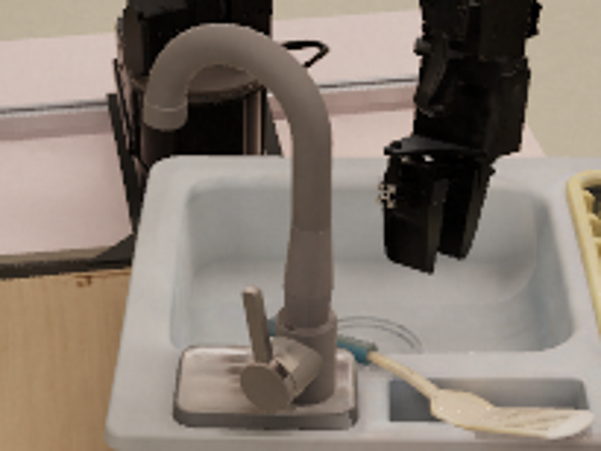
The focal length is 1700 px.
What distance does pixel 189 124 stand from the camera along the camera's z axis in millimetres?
1125

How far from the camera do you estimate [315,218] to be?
752 millimetres

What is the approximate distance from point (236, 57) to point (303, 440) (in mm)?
185

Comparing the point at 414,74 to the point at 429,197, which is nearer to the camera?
the point at 429,197

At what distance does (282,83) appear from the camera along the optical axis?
72.4 centimetres

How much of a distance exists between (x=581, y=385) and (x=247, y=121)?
1.260 ft

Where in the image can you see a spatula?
(441, 402)

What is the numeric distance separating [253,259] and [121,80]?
291 mm

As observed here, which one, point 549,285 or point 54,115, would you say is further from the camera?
point 54,115

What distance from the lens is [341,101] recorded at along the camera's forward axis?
4.378 feet

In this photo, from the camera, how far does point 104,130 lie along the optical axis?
1320mm

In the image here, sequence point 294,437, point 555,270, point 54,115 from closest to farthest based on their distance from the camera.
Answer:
point 294,437 < point 555,270 < point 54,115

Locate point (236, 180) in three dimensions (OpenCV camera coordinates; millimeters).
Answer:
(-38, -27, 1000)

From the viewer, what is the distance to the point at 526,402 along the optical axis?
0.839 meters

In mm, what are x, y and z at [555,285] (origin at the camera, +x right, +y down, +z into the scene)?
(137, 32, 934)

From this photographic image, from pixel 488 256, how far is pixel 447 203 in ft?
0.480

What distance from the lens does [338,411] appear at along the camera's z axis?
0.794 meters

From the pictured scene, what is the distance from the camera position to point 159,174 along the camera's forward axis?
1.000 m
